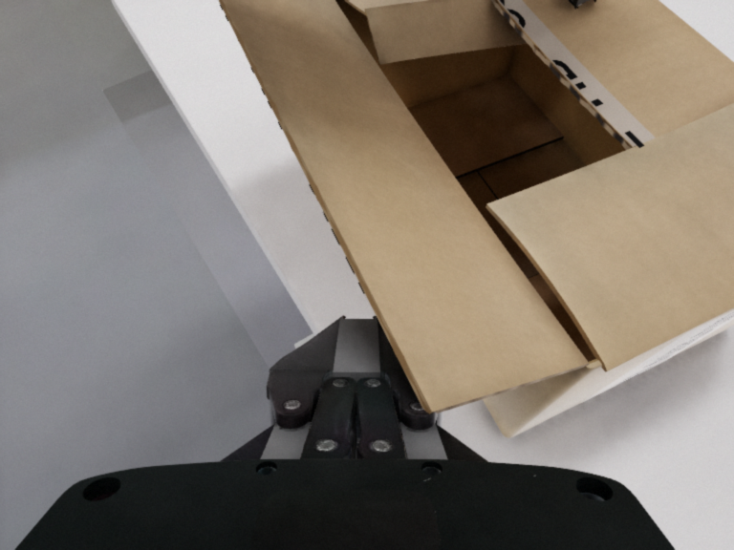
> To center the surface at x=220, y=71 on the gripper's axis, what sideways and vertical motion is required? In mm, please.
left 105 millimeters, up 108 millimeters
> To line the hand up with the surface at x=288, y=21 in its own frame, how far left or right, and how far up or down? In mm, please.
left 29 millimeters, up 112 millimeters
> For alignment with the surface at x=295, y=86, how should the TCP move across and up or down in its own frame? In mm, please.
left 21 millimeters, up 85 millimeters
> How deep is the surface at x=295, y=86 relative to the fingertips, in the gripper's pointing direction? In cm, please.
3.2 centimeters
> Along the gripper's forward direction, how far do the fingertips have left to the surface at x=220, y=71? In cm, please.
25.1 centimeters
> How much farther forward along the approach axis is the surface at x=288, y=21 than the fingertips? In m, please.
0.072 meters
